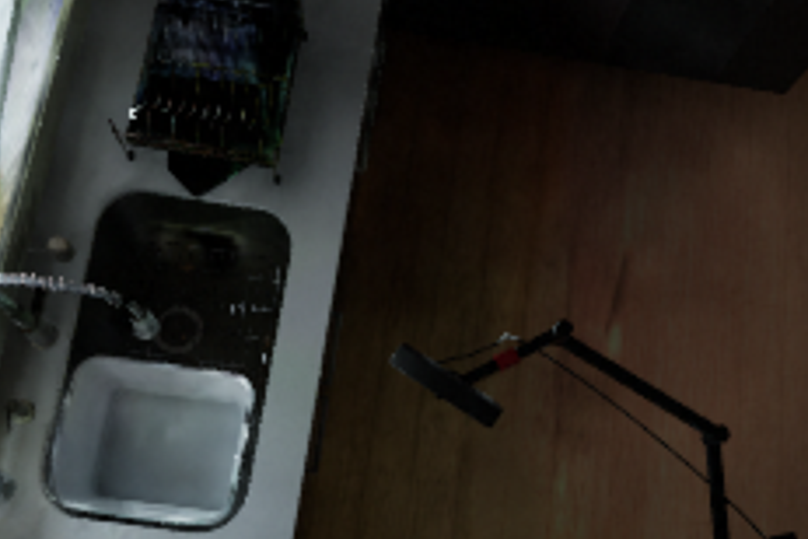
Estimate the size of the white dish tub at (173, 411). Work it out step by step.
Actual size ~ 40.0 cm
Edges: (56, 427), (244, 454)
Apparent size = sqrt((244 - 56)**2 + (454 - 427)**2) = 190 px
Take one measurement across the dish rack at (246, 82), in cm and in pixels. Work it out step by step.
Actual size ~ 30.7 cm
Edges: (141, 66), (289, 95)
Apparent size = sqrt((289 - 141)**2 + (95 - 66)**2) = 151 px
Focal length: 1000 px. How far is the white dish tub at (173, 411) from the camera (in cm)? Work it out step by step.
Distance = focal length * actual size / apparent size = 1000 * 40.0 / 190 = 210.5 cm
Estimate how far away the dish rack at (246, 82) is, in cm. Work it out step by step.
Distance = focal length * actual size / apparent size = 1000 * 30.7 / 151 = 203.3 cm
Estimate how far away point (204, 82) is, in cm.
213.4
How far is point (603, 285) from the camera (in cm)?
311.5
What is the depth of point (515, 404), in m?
2.984
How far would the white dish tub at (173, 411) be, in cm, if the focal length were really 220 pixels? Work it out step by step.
Distance = focal length * actual size / apparent size = 220 * 40.0 / 190 = 46.3 cm
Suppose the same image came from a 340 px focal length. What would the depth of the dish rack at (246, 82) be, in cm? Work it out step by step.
Distance = focal length * actual size / apparent size = 340 * 30.7 / 151 = 69.1 cm
